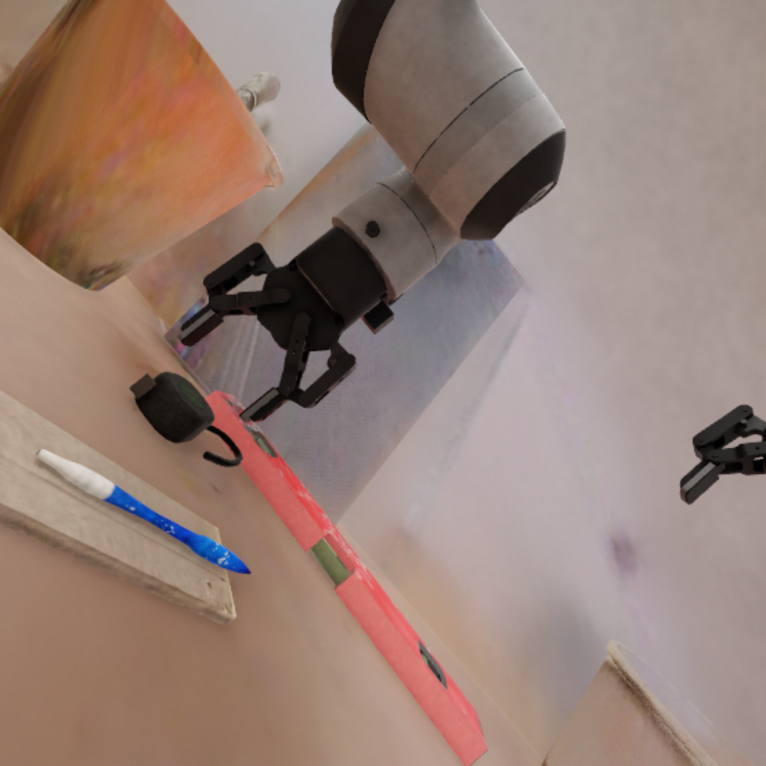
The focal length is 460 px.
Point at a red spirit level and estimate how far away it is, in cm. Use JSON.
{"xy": [282, 479], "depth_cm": 47.8}
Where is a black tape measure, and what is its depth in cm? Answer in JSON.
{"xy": [173, 408], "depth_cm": 36.2}
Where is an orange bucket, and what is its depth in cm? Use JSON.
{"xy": [76, 120], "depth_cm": 36.8}
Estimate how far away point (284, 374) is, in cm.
38.1
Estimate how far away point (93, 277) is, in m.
0.447
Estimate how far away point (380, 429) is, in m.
0.621
